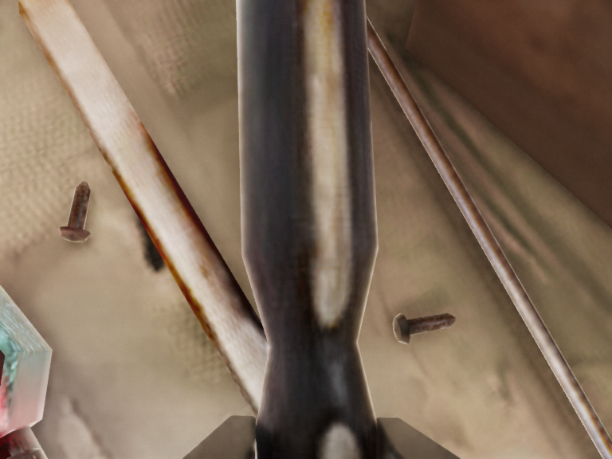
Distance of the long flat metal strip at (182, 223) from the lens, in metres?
0.159 metres

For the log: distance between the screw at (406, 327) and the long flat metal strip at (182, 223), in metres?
0.059 metres

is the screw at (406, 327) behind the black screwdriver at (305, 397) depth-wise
Yes

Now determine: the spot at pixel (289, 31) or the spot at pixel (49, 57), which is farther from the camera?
The spot at pixel (49, 57)

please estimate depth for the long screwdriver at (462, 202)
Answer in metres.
0.152 metres

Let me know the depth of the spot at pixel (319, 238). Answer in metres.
0.095 metres

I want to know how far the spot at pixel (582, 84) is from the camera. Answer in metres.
0.132 metres

